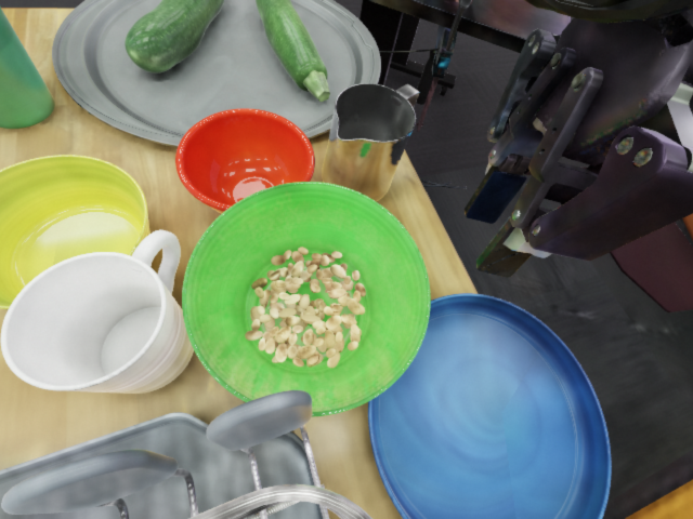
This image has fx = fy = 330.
range delta the silver metal pitcher seen at (361,136) minus the white cup seen at (101,327) - 10.1 cm
viewer distance to the long green vegetable seen at (149,43) - 33.5 cm
depth excess of point (276,45) over point (620,79) - 27.1 cm
the dish rack seen at (110,476) distance to camera - 11.3 cm
distance from camera to point (95,244) - 27.5 cm
depth reading for point (38,210) - 27.0 cm
distance from camera to point (415,177) - 36.0 cm
